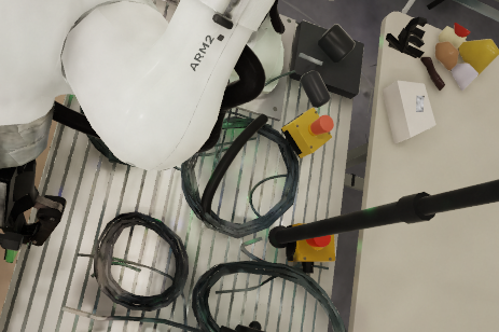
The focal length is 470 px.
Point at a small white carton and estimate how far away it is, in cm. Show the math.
Position in the image: (412, 121)
Opposite edges: (400, 81), (415, 135)
Size in the image = √((415 - 400)² + (135 - 81)²) = 56 px
Physical size ≈ 11.7 cm
Distance from the camera = focal length · physical size / size in the image = 470 · 11.7 / 56 = 98.2 cm
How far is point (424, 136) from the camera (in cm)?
101.6
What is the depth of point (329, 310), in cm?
88.9
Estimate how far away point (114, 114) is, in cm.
31.4
